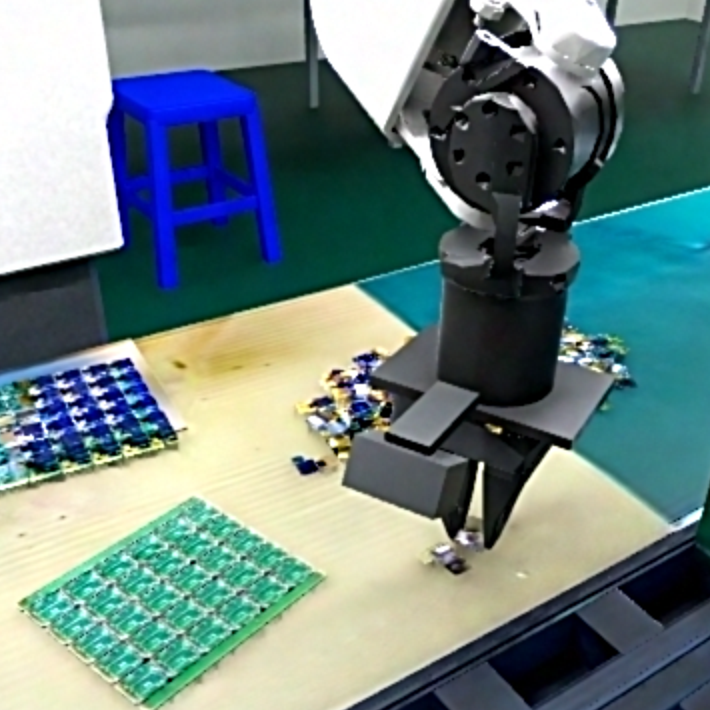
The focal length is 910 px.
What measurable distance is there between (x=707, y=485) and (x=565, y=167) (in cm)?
28.4

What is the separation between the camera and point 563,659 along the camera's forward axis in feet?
1.356

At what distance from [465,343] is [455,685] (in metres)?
0.147

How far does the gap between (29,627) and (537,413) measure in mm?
264

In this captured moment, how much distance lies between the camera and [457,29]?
0.409 metres

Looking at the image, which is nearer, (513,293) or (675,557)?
(513,293)

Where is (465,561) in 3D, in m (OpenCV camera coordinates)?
(0.059, 0.111, 0.481)

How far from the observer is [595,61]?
1.131 ft

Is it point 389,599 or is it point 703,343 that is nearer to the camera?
point 389,599

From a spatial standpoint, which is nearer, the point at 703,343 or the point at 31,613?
the point at 31,613

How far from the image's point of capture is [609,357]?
665 millimetres

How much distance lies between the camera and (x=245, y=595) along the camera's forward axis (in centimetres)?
46.2

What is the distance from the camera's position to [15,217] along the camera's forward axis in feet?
2.588

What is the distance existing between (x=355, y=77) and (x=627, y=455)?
0.296 meters

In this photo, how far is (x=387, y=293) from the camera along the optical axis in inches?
30.24

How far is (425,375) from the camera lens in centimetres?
43.4

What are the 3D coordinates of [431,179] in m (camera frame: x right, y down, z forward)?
(0.034, -0.077, 0.404)
